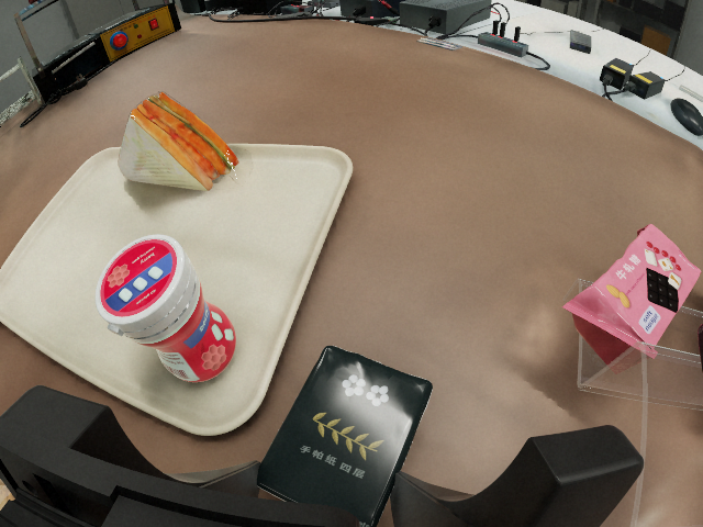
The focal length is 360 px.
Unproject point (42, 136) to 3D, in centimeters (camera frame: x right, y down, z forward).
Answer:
(-67.0, -27.5, 53.9)

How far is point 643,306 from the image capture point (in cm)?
14.0

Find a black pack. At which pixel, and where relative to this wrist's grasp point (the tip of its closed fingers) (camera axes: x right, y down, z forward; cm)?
[339, 466], offset (0.7, -1.0, -0.8)

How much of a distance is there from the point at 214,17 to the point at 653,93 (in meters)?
1.233

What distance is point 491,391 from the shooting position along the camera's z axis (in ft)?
0.623

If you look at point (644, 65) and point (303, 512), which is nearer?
point (303, 512)

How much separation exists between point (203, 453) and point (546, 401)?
0.205 metres

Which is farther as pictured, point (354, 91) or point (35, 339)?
point (354, 91)

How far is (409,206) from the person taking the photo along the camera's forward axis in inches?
11.29

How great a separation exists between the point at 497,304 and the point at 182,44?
0.958 meters

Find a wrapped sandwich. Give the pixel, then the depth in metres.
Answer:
[207, 159], 0.307 metres

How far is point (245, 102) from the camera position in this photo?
1.445 feet

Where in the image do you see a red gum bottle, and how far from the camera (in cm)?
(189, 355), 18.2 cm

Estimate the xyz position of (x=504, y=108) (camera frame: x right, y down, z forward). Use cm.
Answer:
(18.7, -19.0, 38.3)

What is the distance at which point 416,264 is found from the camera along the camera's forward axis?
0.824ft

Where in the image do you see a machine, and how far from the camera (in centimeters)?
[48, 81], 66.6 centimeters

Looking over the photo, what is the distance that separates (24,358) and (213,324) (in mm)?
224

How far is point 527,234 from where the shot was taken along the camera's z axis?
259 mm

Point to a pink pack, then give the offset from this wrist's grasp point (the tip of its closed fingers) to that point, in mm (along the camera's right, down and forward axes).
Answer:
(622, 295), offset (148, -76, 6)

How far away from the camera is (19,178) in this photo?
1.439 ft

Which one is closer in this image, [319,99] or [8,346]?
[8,346]

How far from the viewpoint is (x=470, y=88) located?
41.9cm

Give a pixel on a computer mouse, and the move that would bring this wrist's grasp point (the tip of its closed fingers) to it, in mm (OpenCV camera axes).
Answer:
(694, 121), offset (581, -328, 227)
